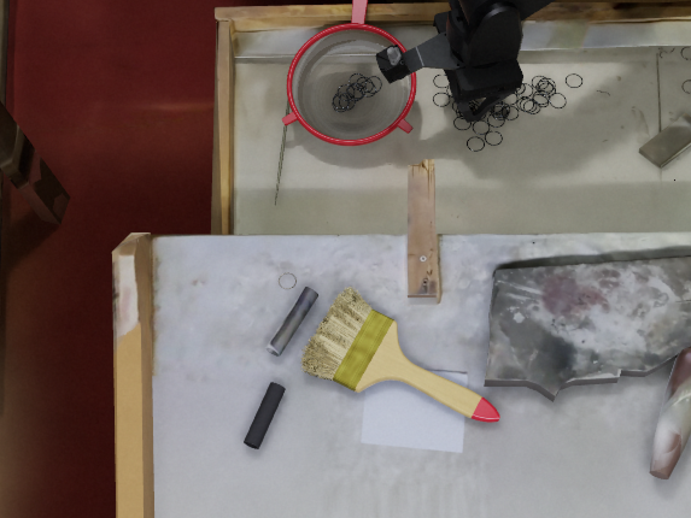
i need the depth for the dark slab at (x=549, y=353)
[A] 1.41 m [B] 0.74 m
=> [A]
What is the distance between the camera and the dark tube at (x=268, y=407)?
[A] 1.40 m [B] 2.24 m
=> [A]
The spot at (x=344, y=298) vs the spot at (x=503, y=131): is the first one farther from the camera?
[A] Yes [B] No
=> [B]
